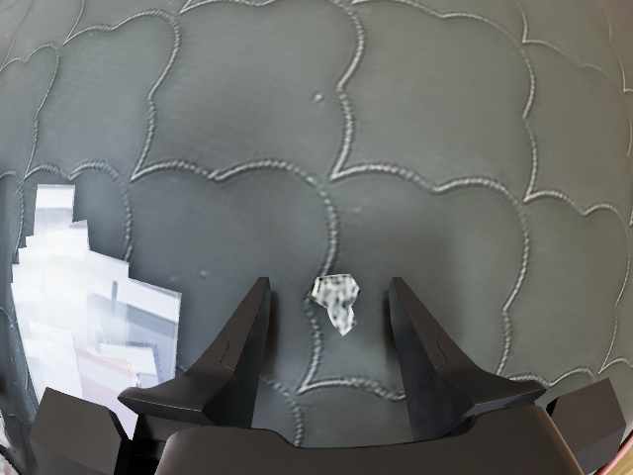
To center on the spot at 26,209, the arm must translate left.
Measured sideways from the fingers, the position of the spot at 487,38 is 10 centimeters right.
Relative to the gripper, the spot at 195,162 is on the left.
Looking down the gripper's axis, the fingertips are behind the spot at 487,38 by 11 centimeters.
